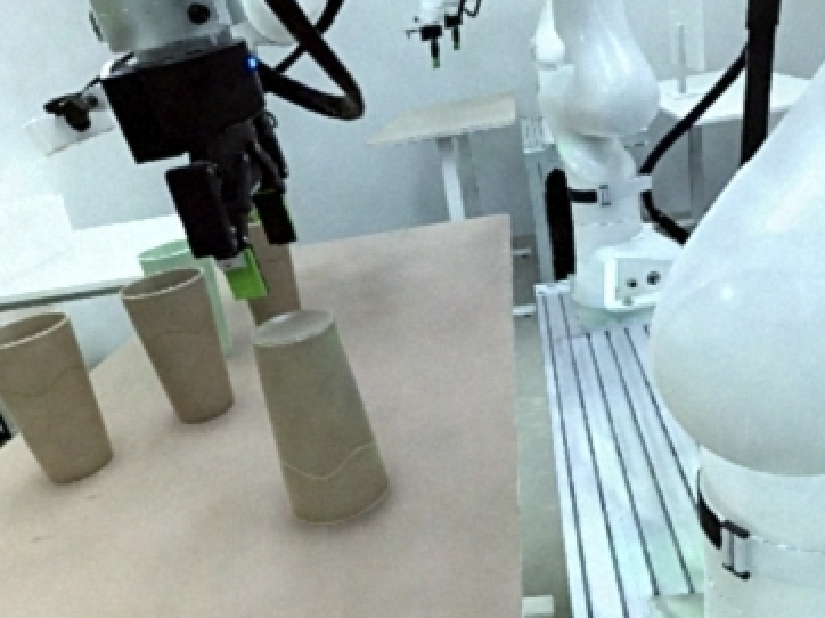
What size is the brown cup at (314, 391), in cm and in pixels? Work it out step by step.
Real span ≈ 17.6 cm
Edges: (295, 310), (346, 521)
Span in pixels = √((346 − 295)² + (521 − 310)²) = 217 px
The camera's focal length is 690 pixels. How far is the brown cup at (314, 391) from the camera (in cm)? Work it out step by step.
Depth = focal length × real span / span in pixels = 690 × 17.6 / 217 = 56.0 cm
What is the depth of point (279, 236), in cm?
56.3
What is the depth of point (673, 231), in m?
1.212
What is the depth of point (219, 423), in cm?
76.2
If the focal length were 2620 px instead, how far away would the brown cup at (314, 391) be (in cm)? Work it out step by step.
Depth = focal length × real span / span in pixels = 2620 × 17.6 / 217 = 212.5 cm
